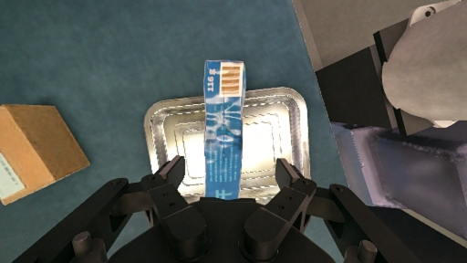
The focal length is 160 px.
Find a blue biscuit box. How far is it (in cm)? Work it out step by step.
Pixel: (219, 157)
Edge pixels: (204, 130), (242, 130)
Size in pixels = 242 - 204 = 38 px
Physical size: about 4.8 cm
Depth = focal length * physical size / size in pixels = 160 * 4.8 / 38 = 20.2 cm
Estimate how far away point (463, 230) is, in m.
0.285
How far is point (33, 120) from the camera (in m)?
0.219
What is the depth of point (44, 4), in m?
0.235
